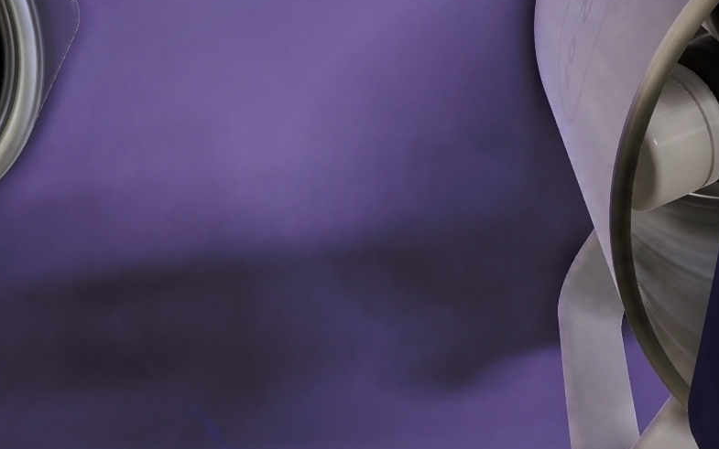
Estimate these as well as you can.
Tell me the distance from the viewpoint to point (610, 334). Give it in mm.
From the lens, point (610, 334) is about 205 mm away.
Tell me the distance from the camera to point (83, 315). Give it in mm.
Point (83, 315) sits 245 mm from the camera.
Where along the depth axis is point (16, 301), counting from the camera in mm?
The estimated depth of point (16, 301) from the camera is 244 mm.
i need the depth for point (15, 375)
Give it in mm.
The scene depth at point (15, 375) is 253 mm.
